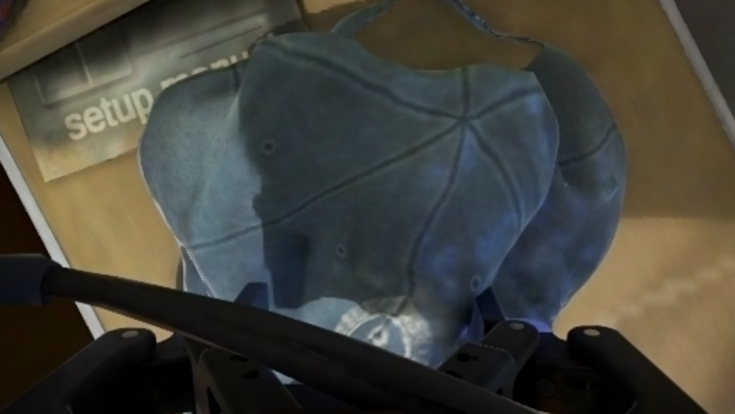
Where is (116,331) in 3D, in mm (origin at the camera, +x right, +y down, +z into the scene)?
(-65, 32, 147)

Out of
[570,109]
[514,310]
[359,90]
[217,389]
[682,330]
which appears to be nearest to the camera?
[217,389]

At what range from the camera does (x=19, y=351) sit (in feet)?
1.39

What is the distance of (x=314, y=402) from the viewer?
11.7cm

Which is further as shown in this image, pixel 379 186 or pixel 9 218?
pixel 9 218

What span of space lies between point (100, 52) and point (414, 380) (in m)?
0.29

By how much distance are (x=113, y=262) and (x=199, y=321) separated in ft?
0.82

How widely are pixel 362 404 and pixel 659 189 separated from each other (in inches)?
10.57

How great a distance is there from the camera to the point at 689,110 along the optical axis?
0.941 feet

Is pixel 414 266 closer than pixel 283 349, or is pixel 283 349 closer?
pixel 283 349

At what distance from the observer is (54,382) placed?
0.12 m

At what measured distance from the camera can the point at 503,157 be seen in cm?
16.3

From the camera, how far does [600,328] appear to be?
0.466 feet

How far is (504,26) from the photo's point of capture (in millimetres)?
291

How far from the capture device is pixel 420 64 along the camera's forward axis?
293 mm

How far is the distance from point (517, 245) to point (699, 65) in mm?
171

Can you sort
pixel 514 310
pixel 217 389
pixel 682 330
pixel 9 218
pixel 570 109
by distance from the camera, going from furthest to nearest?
pixel 9 218 > pixel 682 330 > pixel 570 109 > pixel 514 310 > pixel 217 389

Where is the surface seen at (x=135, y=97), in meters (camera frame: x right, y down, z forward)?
(-0.120, -0.056, 0.295)

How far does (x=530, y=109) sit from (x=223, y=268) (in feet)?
0.40

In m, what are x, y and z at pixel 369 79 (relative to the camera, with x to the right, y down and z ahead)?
(0.001, -0.035, 0.156)

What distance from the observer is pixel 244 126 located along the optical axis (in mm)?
180

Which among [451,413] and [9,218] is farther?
[9,218]
